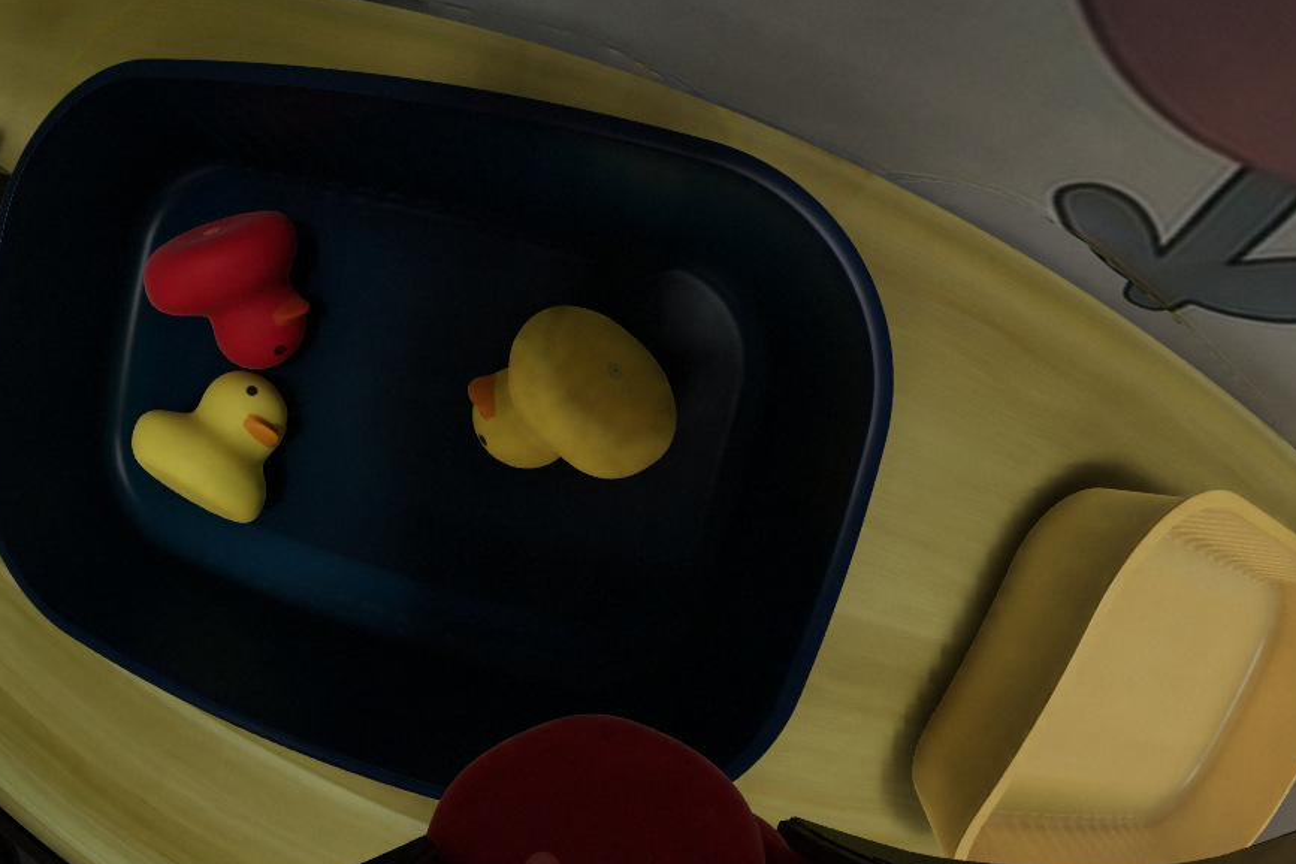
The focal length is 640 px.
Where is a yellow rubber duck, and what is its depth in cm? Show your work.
Position in the image: (603, 372)
Opposite edges: (511, 348), (642, 469)
Apparent size = sqrt((642 - 511)^2 + (469 - 348)^2) = 178 px
Real size: about 4.2 cm
Depth = focal length * real size / apparent size = 640 * 4.2 / 178 = 15.1 cm
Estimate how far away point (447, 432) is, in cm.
18.4
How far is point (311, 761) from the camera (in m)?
0.19
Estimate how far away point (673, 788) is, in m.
0.06
